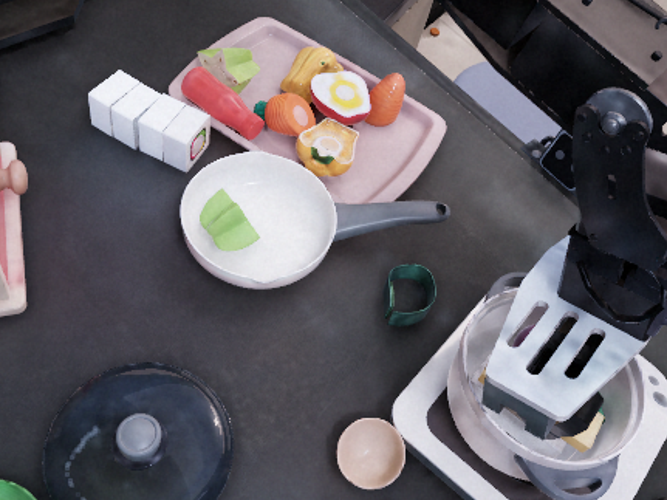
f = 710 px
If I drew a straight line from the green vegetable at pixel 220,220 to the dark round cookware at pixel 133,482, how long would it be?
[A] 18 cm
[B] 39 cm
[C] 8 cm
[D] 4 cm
A
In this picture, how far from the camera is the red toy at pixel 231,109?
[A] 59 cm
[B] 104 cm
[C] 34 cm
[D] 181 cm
A
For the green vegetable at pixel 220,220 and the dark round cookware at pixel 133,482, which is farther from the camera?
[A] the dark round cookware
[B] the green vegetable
B
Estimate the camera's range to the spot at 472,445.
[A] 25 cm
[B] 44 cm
B
